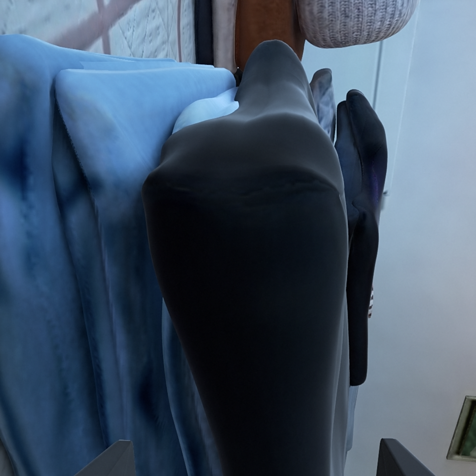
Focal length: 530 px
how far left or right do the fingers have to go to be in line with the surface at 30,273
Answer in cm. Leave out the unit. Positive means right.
-6.2
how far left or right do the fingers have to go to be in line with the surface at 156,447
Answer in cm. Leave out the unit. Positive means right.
-3.7
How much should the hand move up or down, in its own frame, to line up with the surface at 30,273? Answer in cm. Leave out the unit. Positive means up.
2.1
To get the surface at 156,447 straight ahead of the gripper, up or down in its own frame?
down
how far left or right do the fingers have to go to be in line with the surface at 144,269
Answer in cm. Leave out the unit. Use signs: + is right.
-3.6
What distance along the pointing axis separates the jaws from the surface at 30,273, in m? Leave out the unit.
0.042
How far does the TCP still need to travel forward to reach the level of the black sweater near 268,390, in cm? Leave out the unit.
2.0
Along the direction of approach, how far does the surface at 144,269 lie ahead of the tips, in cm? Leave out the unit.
6.1
